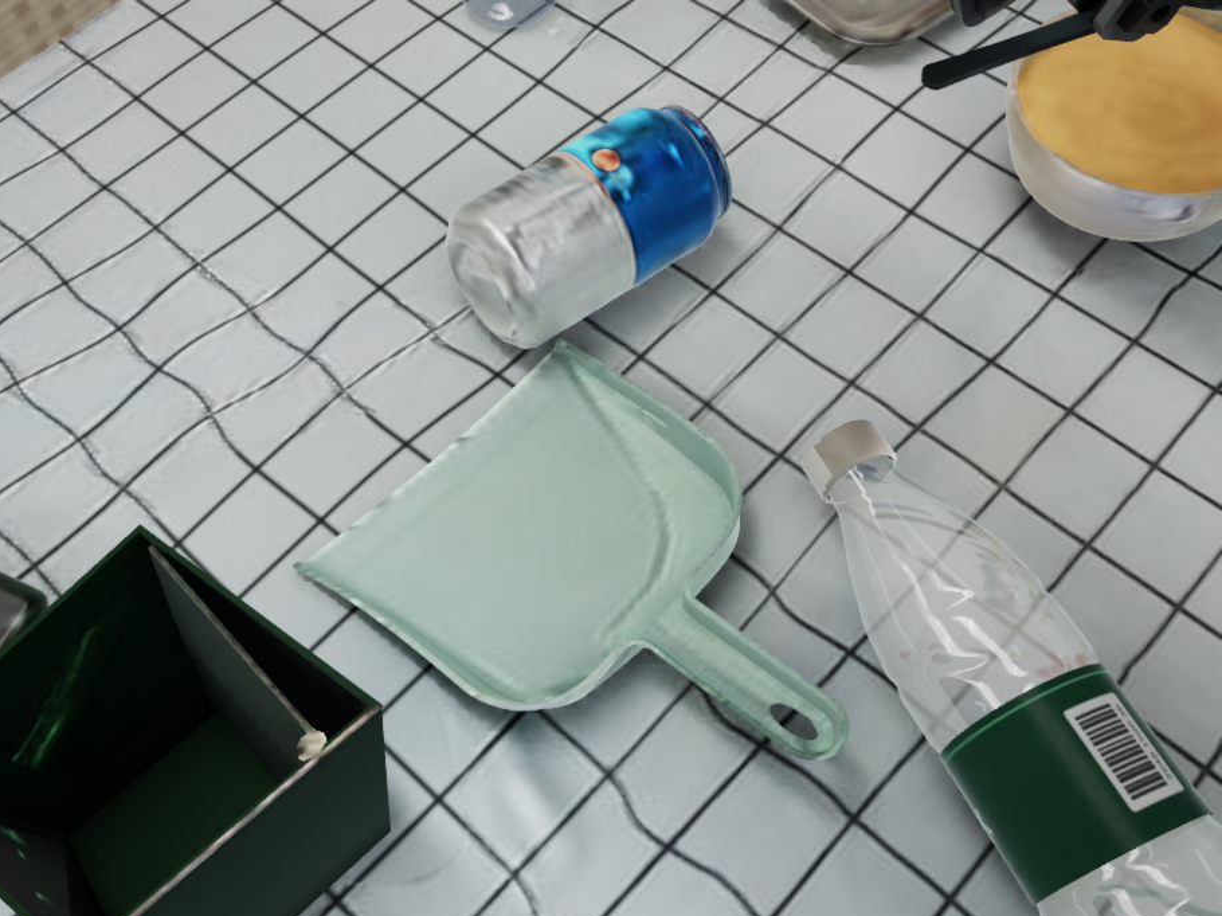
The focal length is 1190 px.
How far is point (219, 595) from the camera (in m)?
0.36
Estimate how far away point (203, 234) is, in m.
0.57
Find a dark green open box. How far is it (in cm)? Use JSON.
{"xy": [65, 774], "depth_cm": 40.3}
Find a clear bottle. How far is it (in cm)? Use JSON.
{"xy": [1093, 885], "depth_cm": 34.8}
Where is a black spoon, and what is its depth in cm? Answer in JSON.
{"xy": [998, 55], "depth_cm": 40.2}
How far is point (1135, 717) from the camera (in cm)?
37.0
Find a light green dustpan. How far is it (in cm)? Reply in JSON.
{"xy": [629, 498], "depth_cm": 47.9}
